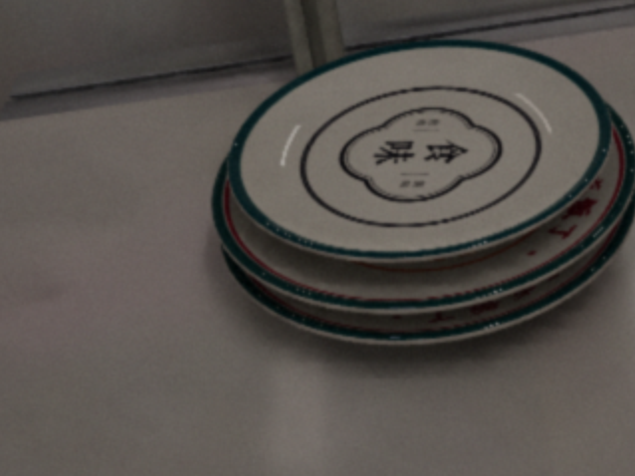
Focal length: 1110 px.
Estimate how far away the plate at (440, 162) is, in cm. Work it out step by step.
Real size: about 18.2 cm
Edge pixels: (229, 182), (610, 119)
Size in the image = sqrt((610 - 229)^2 + (182 - 119)^2) = 386 px
Distance = focal length * real size / size in the image = 1110 * 18.2 / 386 = 52.3 cm
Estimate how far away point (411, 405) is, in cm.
47.0
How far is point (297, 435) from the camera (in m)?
0.463
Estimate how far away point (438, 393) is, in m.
0.475
